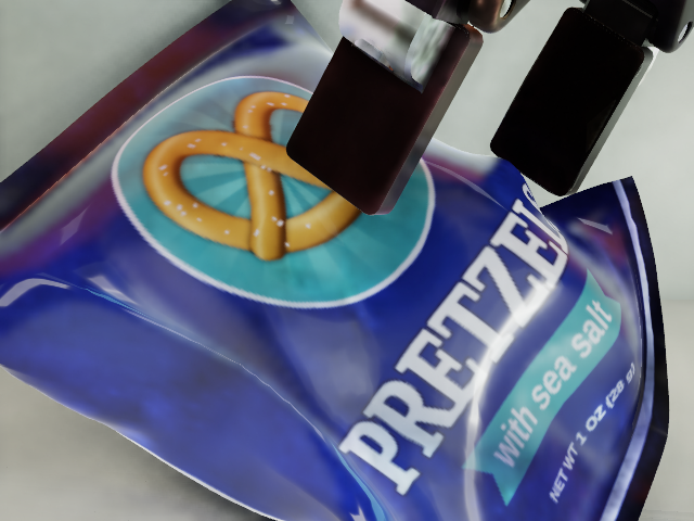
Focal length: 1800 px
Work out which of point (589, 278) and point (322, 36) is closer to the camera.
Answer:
point (589, 278)
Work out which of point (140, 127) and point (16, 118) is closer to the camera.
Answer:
point (140, 127)
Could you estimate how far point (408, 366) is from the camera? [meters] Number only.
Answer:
0.338
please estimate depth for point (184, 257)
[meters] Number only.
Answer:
0.336
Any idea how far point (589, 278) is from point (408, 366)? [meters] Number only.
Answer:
0.046
